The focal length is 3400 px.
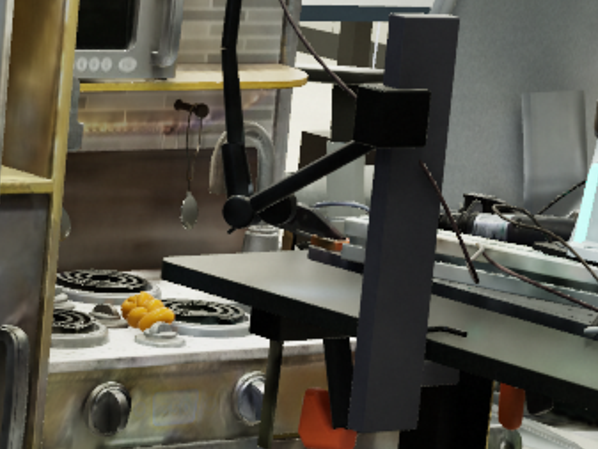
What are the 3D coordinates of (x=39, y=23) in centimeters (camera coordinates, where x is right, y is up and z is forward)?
(-25.5, 19.8, 334.0)

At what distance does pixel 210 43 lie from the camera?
3.898m

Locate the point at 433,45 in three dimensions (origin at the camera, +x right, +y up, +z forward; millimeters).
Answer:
(114, 152, 2880)

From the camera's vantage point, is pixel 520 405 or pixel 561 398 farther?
pixel 520 405

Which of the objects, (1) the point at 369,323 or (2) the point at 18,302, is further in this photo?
(2) the point at 18,302

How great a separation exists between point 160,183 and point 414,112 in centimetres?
107.9

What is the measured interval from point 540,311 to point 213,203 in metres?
0.977

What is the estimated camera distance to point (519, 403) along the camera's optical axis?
136.81 inches

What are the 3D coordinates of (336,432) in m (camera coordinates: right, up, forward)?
(0.036, -0.200, 3.273)

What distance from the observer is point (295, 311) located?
10.076 feet

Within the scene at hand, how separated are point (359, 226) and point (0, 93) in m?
0.418

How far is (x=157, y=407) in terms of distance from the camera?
3477 millimetres

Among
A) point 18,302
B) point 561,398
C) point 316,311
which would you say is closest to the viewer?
point 561,398

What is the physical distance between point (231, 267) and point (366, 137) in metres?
0.378

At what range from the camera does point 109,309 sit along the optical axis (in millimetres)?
3580

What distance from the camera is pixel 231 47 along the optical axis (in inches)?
118.09

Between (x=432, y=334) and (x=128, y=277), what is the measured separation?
2.843 ft

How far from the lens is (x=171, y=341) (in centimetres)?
350.2

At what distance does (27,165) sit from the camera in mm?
3363

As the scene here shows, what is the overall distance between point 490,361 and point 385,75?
258 mm

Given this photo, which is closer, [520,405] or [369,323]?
[369,323]

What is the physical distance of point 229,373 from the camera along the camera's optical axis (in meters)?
3.533

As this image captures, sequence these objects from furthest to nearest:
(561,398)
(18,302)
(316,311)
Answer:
(18,302) > (316,311) > (561,398)
